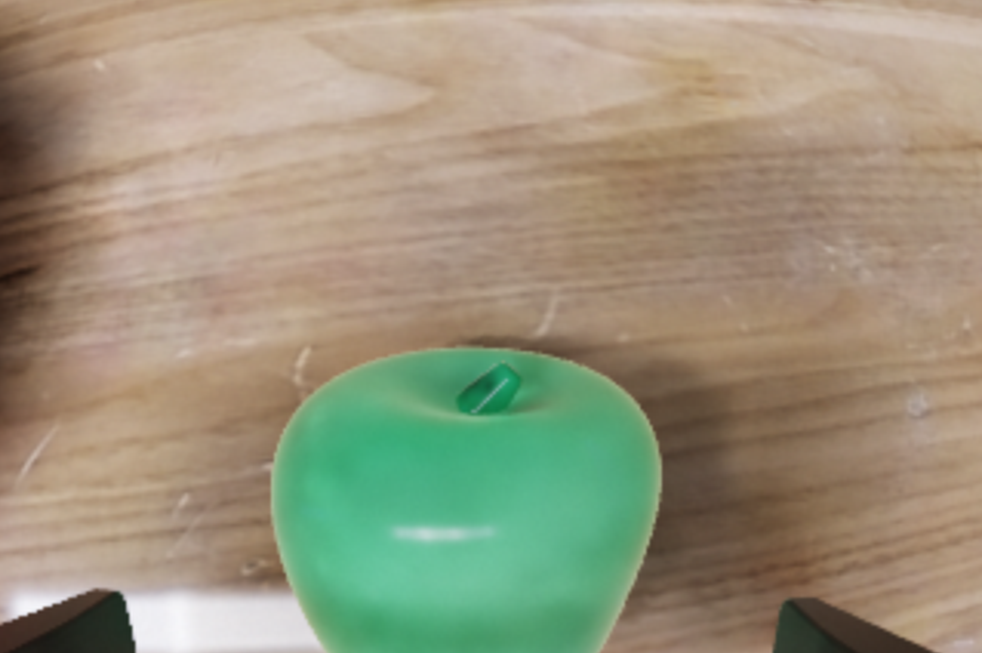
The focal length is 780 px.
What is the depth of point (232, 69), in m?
0.181
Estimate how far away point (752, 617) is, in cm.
18.6
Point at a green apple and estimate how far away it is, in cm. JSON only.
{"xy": [478, 466], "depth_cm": 11.1}
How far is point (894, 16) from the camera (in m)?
0.202
